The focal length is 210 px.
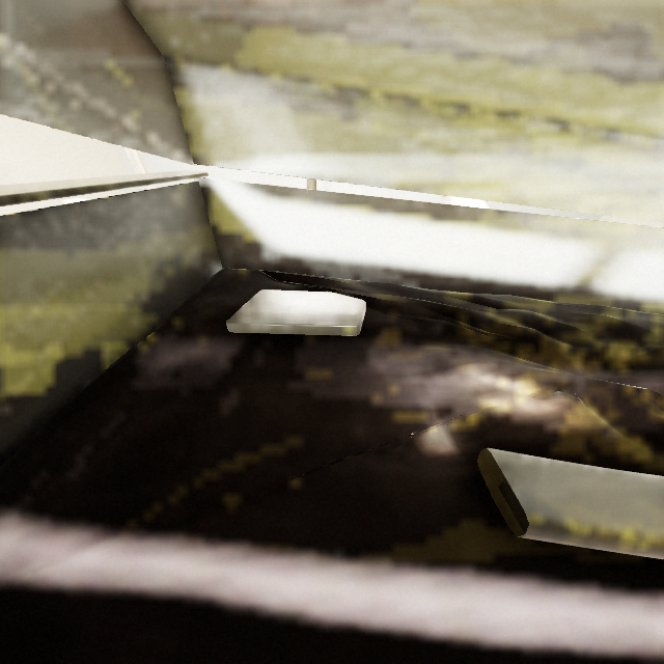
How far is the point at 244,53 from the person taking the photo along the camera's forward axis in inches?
3.76

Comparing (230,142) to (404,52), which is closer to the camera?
(404,52)

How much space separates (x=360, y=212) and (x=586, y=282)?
0.188 meters

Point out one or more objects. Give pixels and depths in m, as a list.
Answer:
- flat bar (592, 497): 0.051 m
- pale slab (274, 313): 0.100 m

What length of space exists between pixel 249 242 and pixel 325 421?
0.489ft

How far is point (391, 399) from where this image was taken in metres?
0.080

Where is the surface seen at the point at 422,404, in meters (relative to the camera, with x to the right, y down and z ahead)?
(0.035, 0.028, 0.081)

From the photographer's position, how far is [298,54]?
93 millimetres

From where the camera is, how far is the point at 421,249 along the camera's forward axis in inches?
6.20

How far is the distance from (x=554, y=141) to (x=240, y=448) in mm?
210

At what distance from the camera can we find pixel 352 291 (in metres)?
0.147

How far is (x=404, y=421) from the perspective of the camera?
0.246 feet

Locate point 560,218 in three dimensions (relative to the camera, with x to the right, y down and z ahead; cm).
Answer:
(15.2, -7.5, 13.9)

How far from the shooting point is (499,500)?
0.166 ft

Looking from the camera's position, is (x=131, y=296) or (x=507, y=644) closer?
(x=507, y=644)

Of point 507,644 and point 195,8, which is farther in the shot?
point 195,8

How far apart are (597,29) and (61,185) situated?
7.70 inches

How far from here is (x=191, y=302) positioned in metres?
0.131
